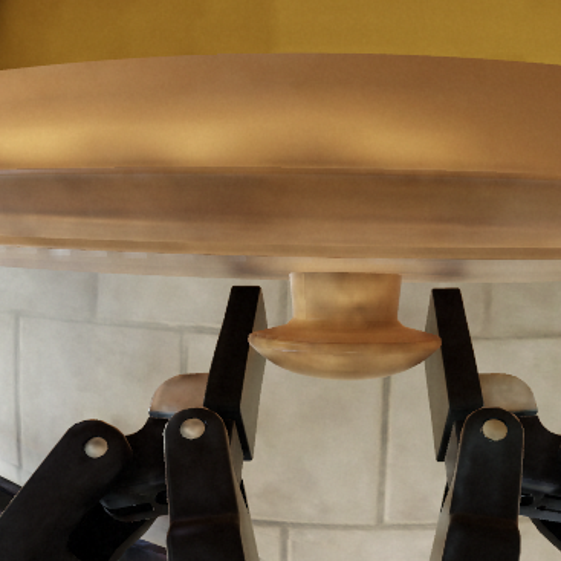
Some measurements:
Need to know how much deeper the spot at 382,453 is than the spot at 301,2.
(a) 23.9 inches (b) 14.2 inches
(a)

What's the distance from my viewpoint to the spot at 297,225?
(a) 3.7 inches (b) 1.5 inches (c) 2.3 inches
(c)

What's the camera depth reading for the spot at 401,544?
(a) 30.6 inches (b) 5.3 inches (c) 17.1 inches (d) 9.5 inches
(a)

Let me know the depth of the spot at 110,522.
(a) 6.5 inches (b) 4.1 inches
(b)

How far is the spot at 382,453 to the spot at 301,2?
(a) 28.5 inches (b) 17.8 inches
(a)

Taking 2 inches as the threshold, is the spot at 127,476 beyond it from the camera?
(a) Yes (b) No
(a)

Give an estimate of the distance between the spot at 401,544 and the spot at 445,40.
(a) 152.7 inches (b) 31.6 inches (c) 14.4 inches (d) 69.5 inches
(b)

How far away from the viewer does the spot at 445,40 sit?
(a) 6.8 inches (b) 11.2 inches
(a)

